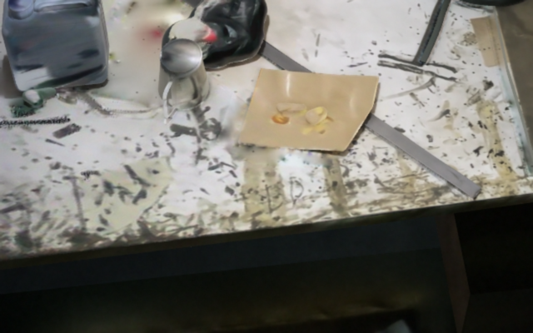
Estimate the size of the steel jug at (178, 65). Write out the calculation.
Real span ≈ 13.7 cm
Edge pixels: (173, 40), (188, 109)
Apparent span = √((188 - 173)² + (109 - 40)²) = 71 px
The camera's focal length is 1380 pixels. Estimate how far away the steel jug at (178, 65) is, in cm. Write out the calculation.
Distance from the camera = focal length · real span / apparent span = 1380 · 13.7 / 71 = 266.3 cm
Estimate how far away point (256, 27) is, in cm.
271.7
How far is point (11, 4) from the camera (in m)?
2.548
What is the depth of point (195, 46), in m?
2.640
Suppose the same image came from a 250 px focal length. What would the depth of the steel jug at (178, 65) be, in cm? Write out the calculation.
Distance from the camera = focal length · real span / apparent span = 250 · 13.7 / 71 = 48.2 cm
